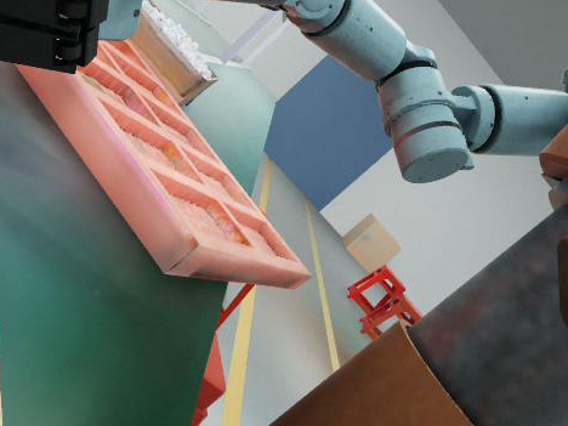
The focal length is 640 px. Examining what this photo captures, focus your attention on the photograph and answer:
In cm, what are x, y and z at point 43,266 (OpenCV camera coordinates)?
(-13.1, 2.9, 34.8)

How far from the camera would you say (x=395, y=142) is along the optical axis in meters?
0.696

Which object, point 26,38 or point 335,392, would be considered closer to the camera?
point 26,38

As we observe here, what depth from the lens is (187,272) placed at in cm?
51.2

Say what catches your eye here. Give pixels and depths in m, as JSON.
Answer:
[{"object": "pink compartment tray", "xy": [125, 146], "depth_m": 0.511}]

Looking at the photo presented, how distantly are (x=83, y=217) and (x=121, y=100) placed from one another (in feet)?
0.977

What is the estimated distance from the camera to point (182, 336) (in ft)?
1.406

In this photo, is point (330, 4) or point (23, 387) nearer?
point (23, 387)

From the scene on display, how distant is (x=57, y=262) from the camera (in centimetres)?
36.4

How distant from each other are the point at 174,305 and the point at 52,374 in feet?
0.564

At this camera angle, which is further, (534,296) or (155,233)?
(155,233)

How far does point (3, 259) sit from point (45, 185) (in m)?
0.115

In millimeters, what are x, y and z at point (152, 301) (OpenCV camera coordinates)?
(-89, 60, 430)

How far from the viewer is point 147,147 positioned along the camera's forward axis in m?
0.645

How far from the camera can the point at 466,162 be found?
2.273 feet

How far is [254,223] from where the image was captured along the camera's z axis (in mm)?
789

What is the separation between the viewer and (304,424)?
47.8 centimetres

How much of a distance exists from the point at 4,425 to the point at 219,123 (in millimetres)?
1143
